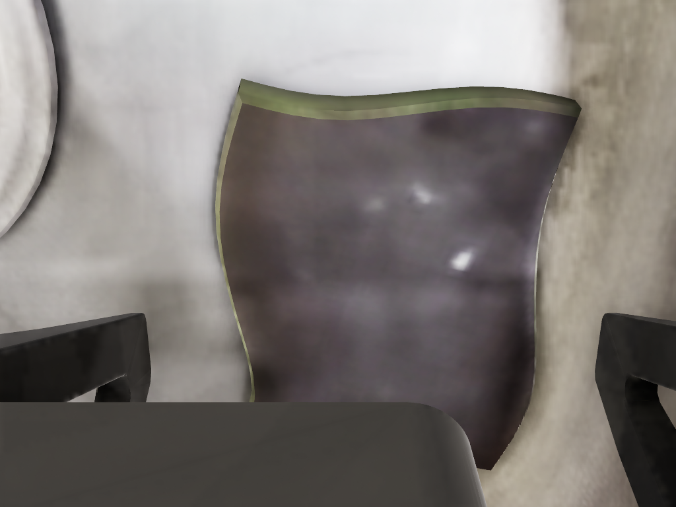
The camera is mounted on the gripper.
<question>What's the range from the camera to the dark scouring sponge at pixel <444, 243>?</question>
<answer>0.16 metres</answer>
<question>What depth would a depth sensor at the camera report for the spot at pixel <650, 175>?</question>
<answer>0.15 metres</answer>
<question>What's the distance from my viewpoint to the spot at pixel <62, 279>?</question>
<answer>0.18 metres</answer>
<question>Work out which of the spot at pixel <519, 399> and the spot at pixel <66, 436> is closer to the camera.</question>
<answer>The spot at pixel <66, 436></answer>
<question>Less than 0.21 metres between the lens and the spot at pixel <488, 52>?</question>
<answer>Yes</answer>
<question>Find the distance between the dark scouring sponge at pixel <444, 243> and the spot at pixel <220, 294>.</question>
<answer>0.06 metres</answer>
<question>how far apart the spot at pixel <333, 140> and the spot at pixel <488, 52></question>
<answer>0.04 metres</answer>
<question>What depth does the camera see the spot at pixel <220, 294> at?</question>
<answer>0.18 metres</answer>
